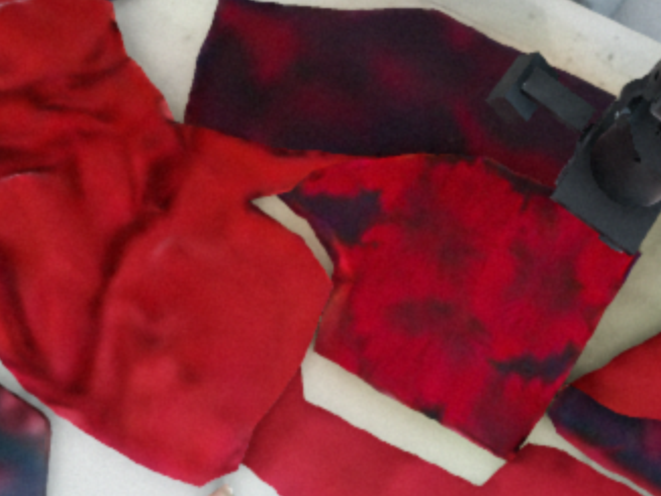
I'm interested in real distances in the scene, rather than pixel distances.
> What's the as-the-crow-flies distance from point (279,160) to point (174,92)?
Around 131 millimeters
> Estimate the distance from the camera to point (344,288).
Around 685 millimeters
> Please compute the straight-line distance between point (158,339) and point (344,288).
Around 159 millimeters
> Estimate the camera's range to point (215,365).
Around 656 millimeters
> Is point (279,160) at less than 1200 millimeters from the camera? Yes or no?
Yes
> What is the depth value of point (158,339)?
Around 684 millimeters
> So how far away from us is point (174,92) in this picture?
Around 768 millimeters
